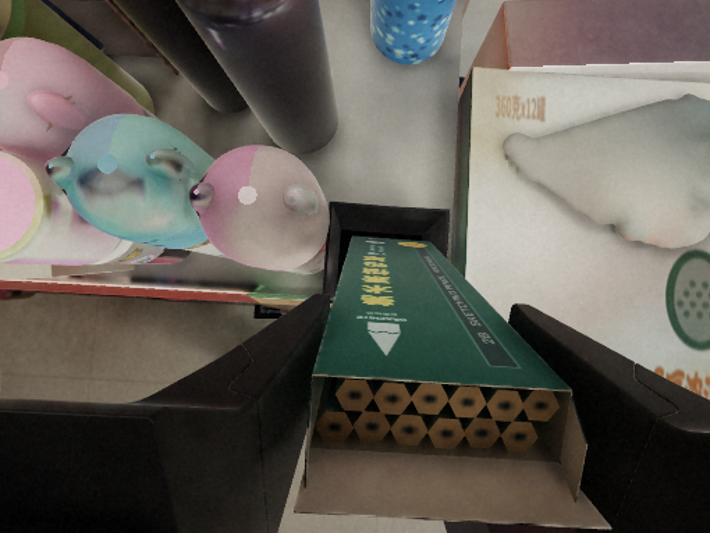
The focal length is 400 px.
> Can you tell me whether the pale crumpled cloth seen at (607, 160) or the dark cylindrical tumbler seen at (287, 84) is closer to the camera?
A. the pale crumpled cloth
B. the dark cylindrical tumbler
B
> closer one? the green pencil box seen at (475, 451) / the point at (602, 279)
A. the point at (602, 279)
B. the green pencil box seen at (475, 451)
B
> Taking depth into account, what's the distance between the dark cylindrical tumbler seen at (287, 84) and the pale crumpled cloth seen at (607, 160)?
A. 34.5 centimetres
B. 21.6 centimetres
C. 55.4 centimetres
B
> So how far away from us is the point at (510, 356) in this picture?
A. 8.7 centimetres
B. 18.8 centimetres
A
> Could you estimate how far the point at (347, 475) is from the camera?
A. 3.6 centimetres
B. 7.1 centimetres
B
